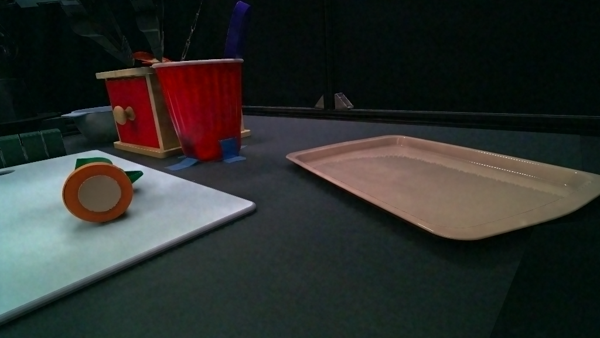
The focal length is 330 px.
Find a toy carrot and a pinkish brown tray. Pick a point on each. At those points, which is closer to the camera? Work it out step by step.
Toy carrot: pixel (96, 196), depth: about 21.3 cm
Pinkish brown tray: pixel (419, 182), depth: about 25.7 cm
Comparison: 21.3 < 25.7
Answer: toy carrot
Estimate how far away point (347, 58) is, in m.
0.580
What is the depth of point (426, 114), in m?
0.485
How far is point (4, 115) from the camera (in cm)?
58.2
